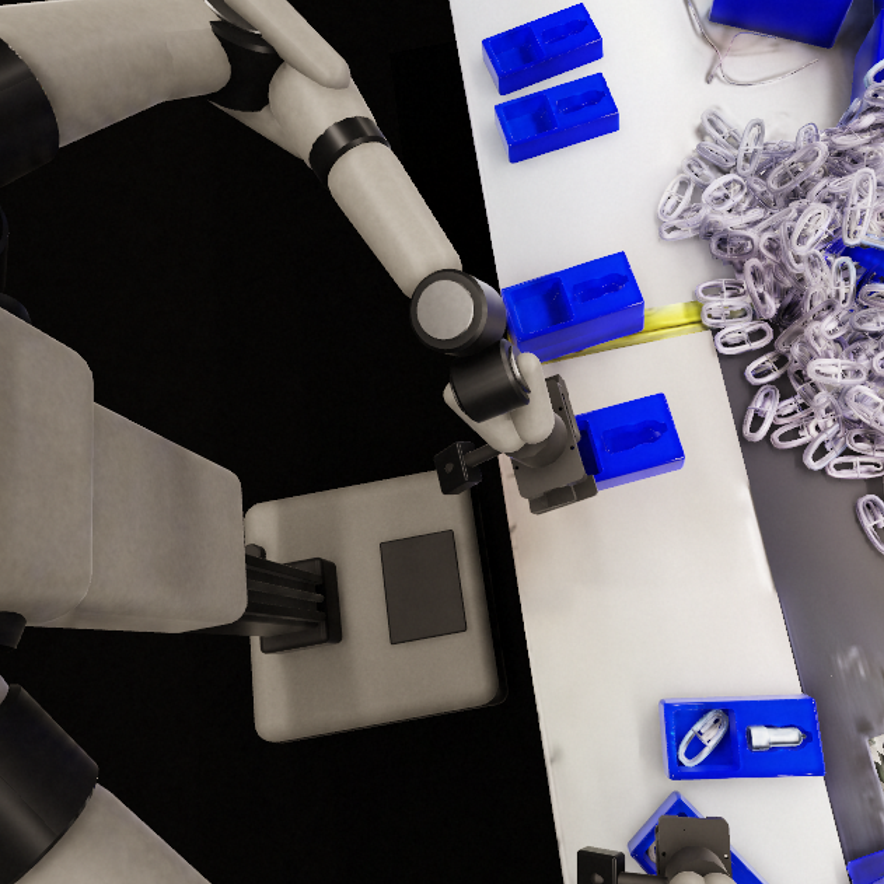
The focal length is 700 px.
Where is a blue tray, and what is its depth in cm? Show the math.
Pixel: (761, 762)
Edges: (661, 740), (819, 734)
Apparent size = √((819 - 661)² + (740 - 734)²) = 158 px
True size ≈ 16.6 cm
Depth = focal length × true size / apparent size = 700 × 16.6 / 158 = 73.5 cm
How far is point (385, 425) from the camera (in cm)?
167.5
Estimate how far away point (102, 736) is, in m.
1.53
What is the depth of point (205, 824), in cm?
146.2
